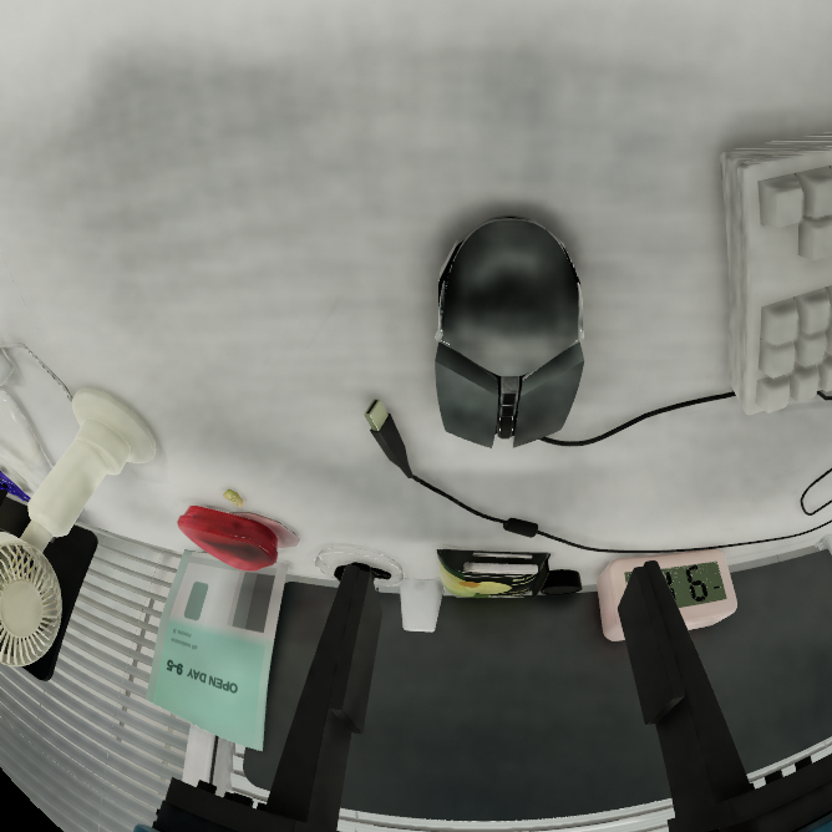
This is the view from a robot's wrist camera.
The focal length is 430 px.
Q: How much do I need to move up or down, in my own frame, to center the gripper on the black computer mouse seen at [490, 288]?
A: Up 6 cm.
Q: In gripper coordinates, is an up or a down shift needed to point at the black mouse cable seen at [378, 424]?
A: Down.
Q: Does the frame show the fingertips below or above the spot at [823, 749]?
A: Above.
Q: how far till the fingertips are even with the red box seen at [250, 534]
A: 15 cm.
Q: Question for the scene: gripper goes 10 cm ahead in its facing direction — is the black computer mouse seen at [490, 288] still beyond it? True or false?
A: False.
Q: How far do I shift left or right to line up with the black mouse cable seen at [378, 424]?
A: Left 6 cm.
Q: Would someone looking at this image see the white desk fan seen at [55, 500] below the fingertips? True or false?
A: False.
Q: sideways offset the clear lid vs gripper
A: Left 9 cm.
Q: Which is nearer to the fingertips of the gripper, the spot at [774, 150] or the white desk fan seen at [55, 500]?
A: The spot at [774, 150].
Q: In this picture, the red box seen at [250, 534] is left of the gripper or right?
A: Left.
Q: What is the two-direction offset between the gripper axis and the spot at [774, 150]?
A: Right 11 cm; up 13 cm.
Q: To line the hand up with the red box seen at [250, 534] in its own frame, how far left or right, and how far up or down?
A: Left 20 cm; down 16 cm.
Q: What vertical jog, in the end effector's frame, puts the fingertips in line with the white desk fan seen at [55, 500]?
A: Down 5 cm.
